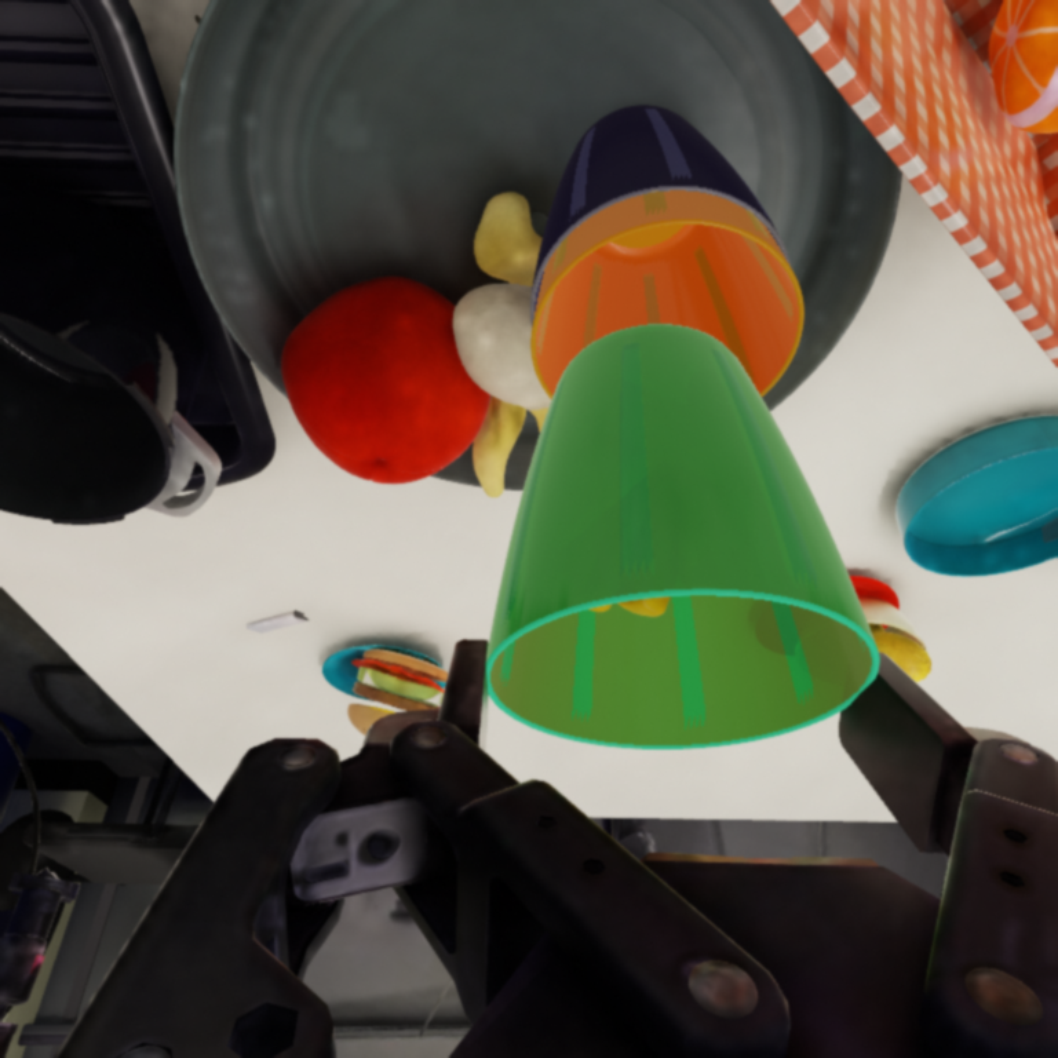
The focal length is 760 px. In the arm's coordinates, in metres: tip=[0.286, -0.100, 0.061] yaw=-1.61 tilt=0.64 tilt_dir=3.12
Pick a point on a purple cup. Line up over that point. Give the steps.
Purple cup: at (590, 178)
Where the gripper would land: (642, 515)
Gap right in the image ≈ -0.014 m
Gap up in the image ≈ 0.040 m
Image right, in the arm's axes = (cos(yaw), sin(yaw)) = (cos(-1.61), sin(-1.61)) = (-0.039, -0.999)
Image up, in the arm's axes = (-sin(yaw), cos(yaw)) = (0.999, -0.039)
Move = gap right × image right + gap up × image up = -0.014 × (-0.039, -0.999) + 0.040 × (0.999, -0.039) = (0.041, 0.012) m
Target = tip + move = (0.286, -0.100) + (0.041, 0.012) = (0.327, -0.088) m
Length of the move = √(0.041² + 0.012²) = 0.043 m
Lined up before moving (within 0.02 m)? 0.043 ≥ 0.02, so no
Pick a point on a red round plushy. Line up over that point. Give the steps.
Red round plushy: at (389, 418)
Where the gripper would land: (642, 515)
Gap right in the image ≈ -0.080 m
Gap up in the image ≈ -0.047 m (as if seen from straight overhead; perspective puts the point's pixel above the landing spot)
Image right, in the arm's axes = (cos(yaw), sin(yaw)) = (cos(-1.61), sin(-1.61)) = (-0.039, -0.999)
Image up, in the arm's axes = (-sin(yaw), cos(yaw)) = (0.999, -0.039)
Move = gap right × image right + gap up × image up = -0.080 × (-0.039, -0.999) + (-0.047) × (0.999, -0.039) = (-0.044, 0.082) m
Target = tip + move = (0.286, -0.100) + (-0.044, 0.082) = (0.242, -0.018) m
Length of the move = √((-0.044)² + 0.082²) = 0.093 m
Lined up before moving (within 0.02 m)? 0.093 ≥ 0.02, so no
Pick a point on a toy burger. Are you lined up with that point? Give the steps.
Toy burger: at (380, 678)
Where the gripper would land: (642, 515)
Gap right in the image ≈ -0.125 m
Gap up in the image ≈ -0.347 m
Image right, in the arm's axes = (cos(yaw), sin(yaw)) = (cos(-1.61), sin(-1.61)) = (-0.039, -0.999)
Image up, in the arm's axes = (-sin(yaw), cos(yaw)) = (0.999, -0.039)
Move = gap right × image right + gap up × image up = -0.125 × (-0.039, -0.999) + (-0.347) × (0.999, -0.039) = (-0.342, 0.138) m
Target = tip + move = (0.286, -0.100) + (-0.342, 0.138) = (-0.056, 0.038) m
Length of the move = √((-0.342)² + 0.138²) = 0.369 m
Lined up (within 0.02 m)? 0.369 ≥ 0.02, so no
